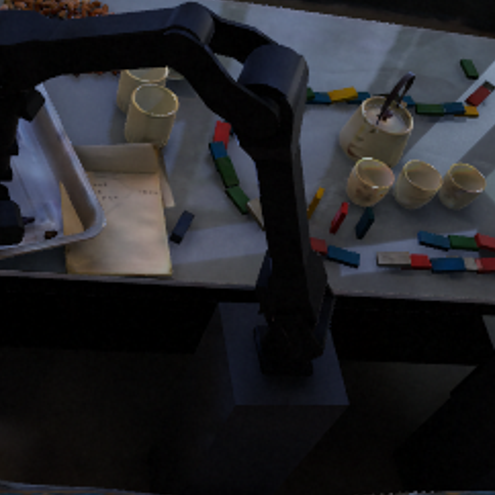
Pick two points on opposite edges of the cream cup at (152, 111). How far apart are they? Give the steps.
Actual size ≈ 8.1 cm
Endpoints: (145, 142), (158, 86)
Apparent size = sqrt((158 - 145)^2 + (142 - 86)^2) = 57 px
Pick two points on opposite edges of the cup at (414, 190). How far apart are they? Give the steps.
Actual size ≈ 7.2 cm
Endpoints: (406, 208), (428, 163)
Apparent size = sqrt((428 - 406)^2 + (208 - 163)^2) = 50 px
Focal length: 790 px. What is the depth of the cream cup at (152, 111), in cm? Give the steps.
Distance = focal length * actual size / apparent size = 790 * 8.1 / 57 = 112.3 cm
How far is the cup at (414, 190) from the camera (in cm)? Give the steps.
Distance = focal length * actual size / apparent size = 790 * 7.2 / 50 = 113.8 cm
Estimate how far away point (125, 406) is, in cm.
138.4
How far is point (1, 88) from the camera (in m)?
0.726
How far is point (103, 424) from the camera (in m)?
1.354
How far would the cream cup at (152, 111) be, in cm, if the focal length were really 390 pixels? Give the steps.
Distance = focal length * actual size / apparent size = 390 * 8.1 / 57 = 55.4 cm
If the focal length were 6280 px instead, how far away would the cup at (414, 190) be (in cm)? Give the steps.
Distance = focal length * actual size / apparent size = 6280 * 7.2 / 50 = 904.3 cm
